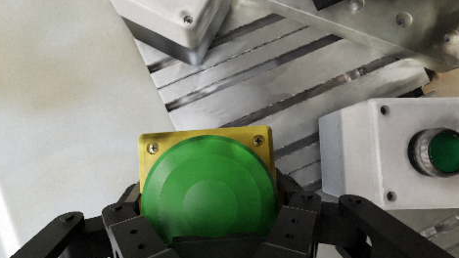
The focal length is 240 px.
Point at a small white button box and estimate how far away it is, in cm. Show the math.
Location: (372, 166)
Endpoints: (400, 97), (403, 209)
Size in the image = sqrt((403 - 400)^2 + (209 - 97)^2) = 112 px
True size ≈ 6.9 cm
Distance = focal length * true size / size in the image = 240 * 6.9 / 112 = 14.8 cm
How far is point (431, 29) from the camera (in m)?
0.215
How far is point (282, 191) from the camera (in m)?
0.119
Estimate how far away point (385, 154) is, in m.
0.148
